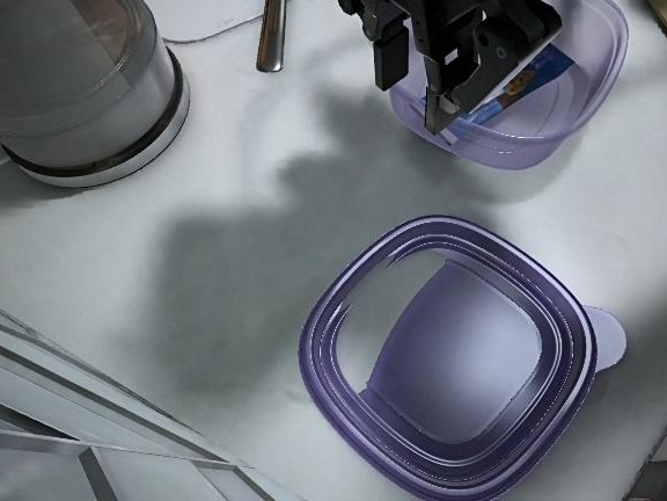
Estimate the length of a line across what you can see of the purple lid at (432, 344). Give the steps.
Physical span ≈ 16.9 cm
Opposite edges: (340, 273), (556, 441)
Apparent span = √((556 − 340)² + (441 − 273)²) = 274 px
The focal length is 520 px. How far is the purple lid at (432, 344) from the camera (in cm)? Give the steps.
Distance from the camera = focal length × physical span ÷ apparent span = 520 × 16.9 ÷ 274 = 32.1 cm
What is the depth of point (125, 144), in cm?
39.3
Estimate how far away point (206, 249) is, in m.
0.38
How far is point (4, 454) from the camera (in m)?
0.11
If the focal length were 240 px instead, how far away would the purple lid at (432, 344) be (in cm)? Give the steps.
Distance from the camera = focal length × physical span ÷ apparent span = 240 × 16.9 ÷ 274 = 14.8 cm
